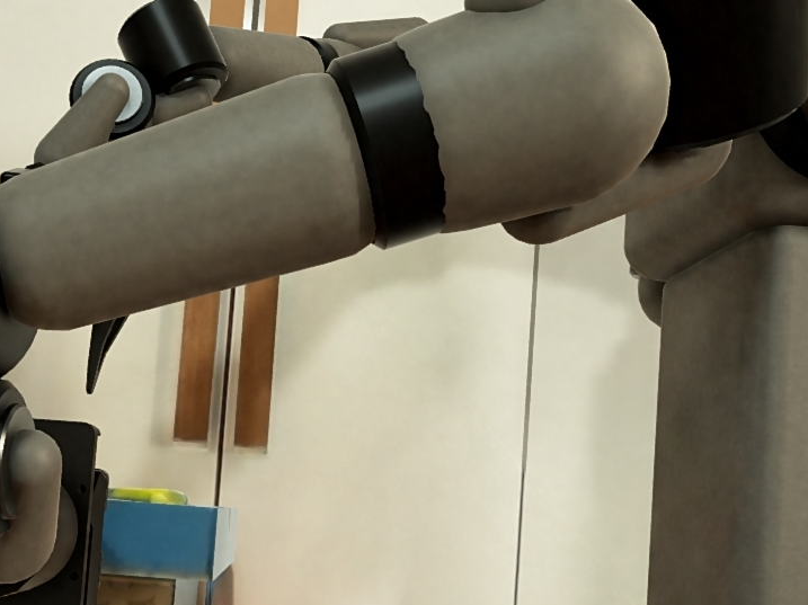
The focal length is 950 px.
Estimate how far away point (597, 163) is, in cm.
29.5
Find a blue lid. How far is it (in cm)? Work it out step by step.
Position in the image: (169, 544)
Edge pixels: (165, 577), (171, 503)
Size in pixels = √((171 − 165)² + (577 − 503)²) = 74 px
True size ≈ 4.2 cm
Distance from the camera = focal length × true size / size in pixels = 950 × 4.2 / 74 = 53.9 cm
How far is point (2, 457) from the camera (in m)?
0.321
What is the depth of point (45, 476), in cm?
33.2
